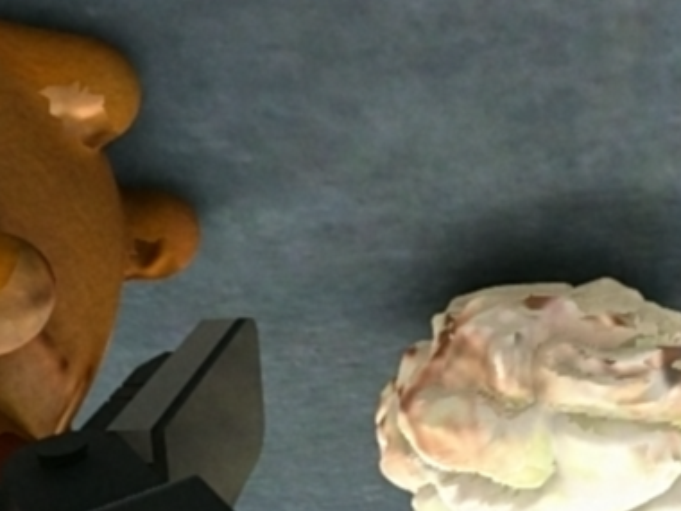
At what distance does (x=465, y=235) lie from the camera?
1.047 ft

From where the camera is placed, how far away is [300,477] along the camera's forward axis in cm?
49.1

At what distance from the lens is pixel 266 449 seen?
0.467 m

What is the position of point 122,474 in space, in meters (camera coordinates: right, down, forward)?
(-0.021, 0.021, 0.106)

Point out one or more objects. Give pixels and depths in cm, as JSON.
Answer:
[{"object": "white ruffled ball", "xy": [649, 438], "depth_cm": 26.8}]

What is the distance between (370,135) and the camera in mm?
284

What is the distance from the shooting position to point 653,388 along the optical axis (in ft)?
0.893

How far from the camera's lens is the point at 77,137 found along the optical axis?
0.853 feet

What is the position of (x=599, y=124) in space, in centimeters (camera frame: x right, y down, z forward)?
(7.4, -3.7, 26.9)

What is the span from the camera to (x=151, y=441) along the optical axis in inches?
4.61

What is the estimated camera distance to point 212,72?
27.1 centimetres
